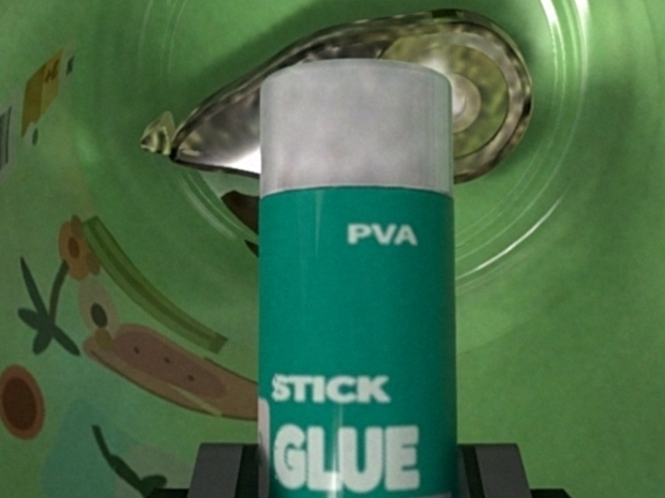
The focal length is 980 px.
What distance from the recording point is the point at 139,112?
22.9cm

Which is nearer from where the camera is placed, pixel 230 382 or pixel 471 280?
pixel 230 382

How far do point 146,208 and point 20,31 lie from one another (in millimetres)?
89

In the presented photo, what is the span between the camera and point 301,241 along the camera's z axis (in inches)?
4.31

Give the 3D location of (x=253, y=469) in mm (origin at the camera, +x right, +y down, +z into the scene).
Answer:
(-9, 24, 109)

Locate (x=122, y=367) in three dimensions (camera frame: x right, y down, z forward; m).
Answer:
(-0.042, 0.024, 0.198)

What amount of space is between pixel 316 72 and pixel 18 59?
69 mm

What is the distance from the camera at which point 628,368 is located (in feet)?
0.626

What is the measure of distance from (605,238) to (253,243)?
8.6cm

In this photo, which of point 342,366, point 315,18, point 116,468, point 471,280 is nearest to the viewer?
point 342,366

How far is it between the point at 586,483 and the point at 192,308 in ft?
0.322

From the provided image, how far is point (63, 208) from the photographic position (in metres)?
0.198

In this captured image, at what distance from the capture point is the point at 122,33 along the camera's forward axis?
0.718ft

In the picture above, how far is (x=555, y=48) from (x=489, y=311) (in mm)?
64

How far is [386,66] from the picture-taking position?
110mm

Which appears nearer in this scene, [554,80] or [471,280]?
[554,80]

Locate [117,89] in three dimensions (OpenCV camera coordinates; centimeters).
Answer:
(-4.9, -3.6, 22.4)

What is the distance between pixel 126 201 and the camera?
23.0cm

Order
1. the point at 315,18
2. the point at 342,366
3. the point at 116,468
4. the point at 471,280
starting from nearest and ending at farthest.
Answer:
the point at 342,366 < the point at 116,468 < the point at 315,18 < the point at 471,280

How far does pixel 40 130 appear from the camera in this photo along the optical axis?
7.30 inches

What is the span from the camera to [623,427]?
0.600ft

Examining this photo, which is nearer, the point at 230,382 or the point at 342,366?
the point at 342,366

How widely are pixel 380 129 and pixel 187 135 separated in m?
0.113
